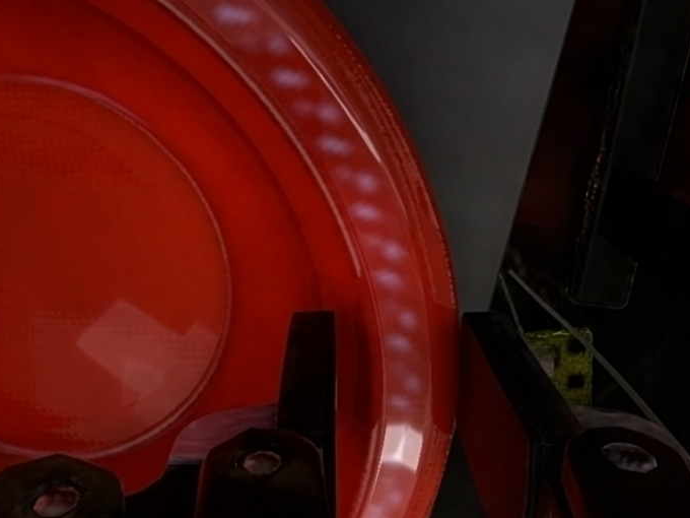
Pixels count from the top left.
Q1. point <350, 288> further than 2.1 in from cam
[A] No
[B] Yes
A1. B

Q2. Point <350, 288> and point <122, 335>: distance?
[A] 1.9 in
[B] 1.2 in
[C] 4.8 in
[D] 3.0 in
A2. D

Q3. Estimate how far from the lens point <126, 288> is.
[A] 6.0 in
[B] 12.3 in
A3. A

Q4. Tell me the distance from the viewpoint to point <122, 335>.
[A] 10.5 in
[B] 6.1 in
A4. B

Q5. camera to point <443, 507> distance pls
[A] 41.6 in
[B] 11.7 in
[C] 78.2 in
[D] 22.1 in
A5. A

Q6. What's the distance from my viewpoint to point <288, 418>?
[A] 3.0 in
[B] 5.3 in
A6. A

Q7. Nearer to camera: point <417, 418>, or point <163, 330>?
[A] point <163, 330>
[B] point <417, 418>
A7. B

